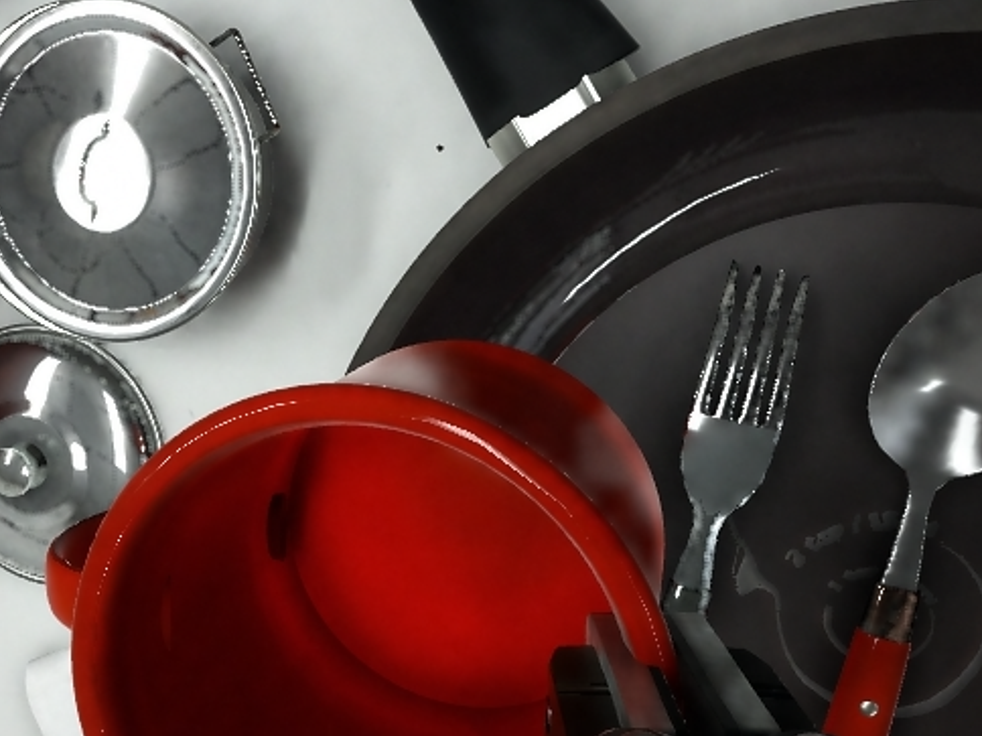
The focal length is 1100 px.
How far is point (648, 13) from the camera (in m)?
0.304
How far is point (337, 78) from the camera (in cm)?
33.3
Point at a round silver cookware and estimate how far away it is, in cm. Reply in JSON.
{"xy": [104, 191], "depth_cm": 31.9}
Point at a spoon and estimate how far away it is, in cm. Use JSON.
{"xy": [960, 418], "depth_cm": 29.2}
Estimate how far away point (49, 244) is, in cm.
33.0
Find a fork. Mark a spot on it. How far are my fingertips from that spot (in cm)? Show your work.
Where the fingertips would meet: pixel (636, 676), depth ≈ 16.3 cm
Fork: pixel (735, 451), depth ≈ 29.8 cm
Ahead = object depth - fingertip depth = 29.8 - 16.3 = 13.5 cm
Right of the fingertips ≈ 6.0 cm
Down from the fingertips ≈ -2.4 cm
Distance = √(ahead² + right² + down²) = √(13.5² + 6.0² + (-2.4)²) = 15.0 cm
